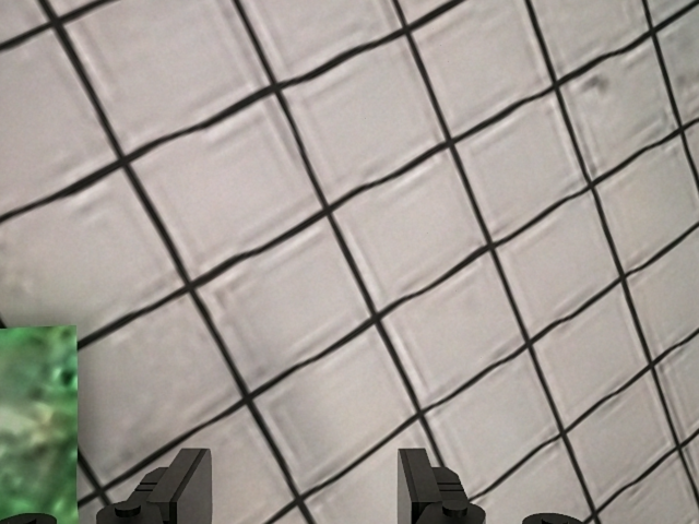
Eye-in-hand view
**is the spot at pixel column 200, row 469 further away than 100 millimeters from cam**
Yes.

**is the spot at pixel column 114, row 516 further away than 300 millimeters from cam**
No.

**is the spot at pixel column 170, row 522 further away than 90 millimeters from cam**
Yes.

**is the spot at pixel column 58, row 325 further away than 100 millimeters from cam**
Yes.

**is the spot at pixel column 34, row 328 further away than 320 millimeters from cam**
No.

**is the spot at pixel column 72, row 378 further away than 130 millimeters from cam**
Yes.

